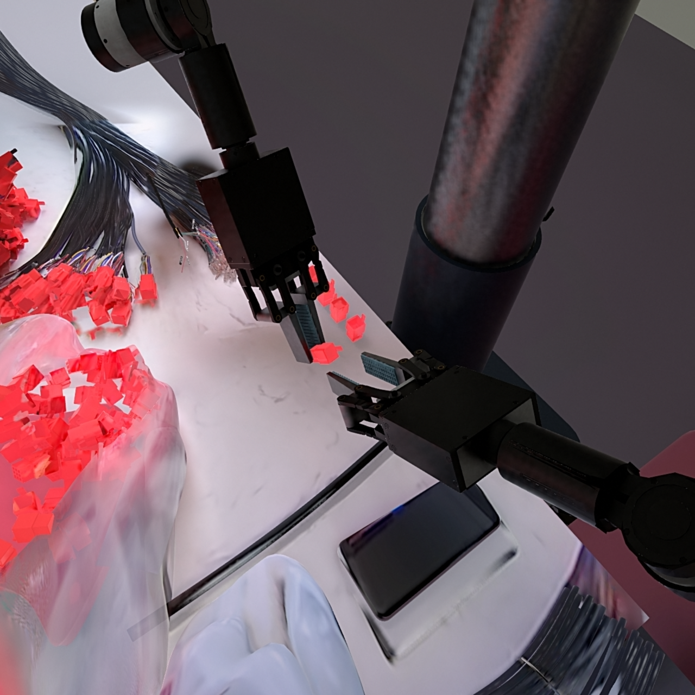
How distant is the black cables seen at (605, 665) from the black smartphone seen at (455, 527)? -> Looks like 7.0 inches.
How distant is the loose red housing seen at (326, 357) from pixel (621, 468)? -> Looks like 13.6 inches.
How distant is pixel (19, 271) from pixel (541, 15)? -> Looks like 26.2 inches.
